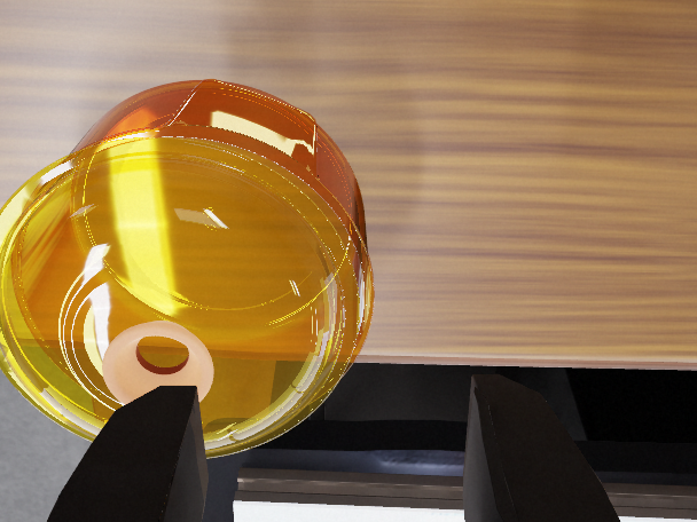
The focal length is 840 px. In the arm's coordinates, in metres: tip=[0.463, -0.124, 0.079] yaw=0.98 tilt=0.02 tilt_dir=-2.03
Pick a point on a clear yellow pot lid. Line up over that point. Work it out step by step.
Clear yellow pot lid: pixel (213, 231)
Where the gripper would land: (339, 271)
Error right in the image: about -0.026 m
Error up in the image: about 0.016 m
Image right, in the arm's axes = (cos(yaw), sin(yaw)) = (cos(0.98), sin(0.98)) = (0.557, 0.830)
Image up, in the arm's axes = (-sin(yaw), cos(yaw)) = (-0.830, 0.557)
Move = error right * image right + error up * image up = -0.026 * (0.557, 0.830) + 0.016 * (-0.830, 0.557) = (-0.028, -0.013) m
New position = tip + move = (0.463, -0.124) + (-0.028, -0.013) = (0.435, -0.137) m
Length of the move = sqrt((-0.028)^2 + (-0.013)^2) = 0.031 m
Lined up before moving (within 0.02 m)? 0.031 >= 0.02, so no
